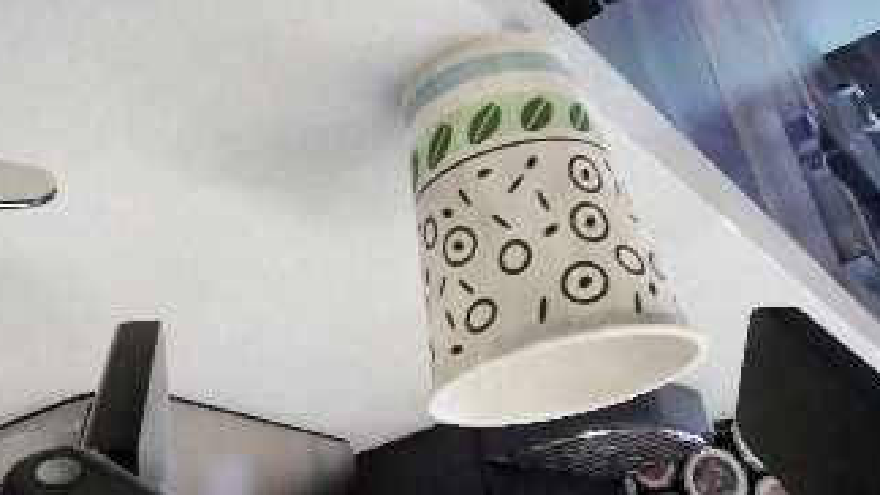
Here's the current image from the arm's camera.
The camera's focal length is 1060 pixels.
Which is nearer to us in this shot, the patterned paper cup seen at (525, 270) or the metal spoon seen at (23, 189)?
The metal spoon.

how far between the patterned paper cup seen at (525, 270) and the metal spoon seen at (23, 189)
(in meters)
0.154 m.

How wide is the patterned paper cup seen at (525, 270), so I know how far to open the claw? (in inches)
2.8 in.

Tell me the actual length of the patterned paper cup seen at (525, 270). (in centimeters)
13.2 cm.

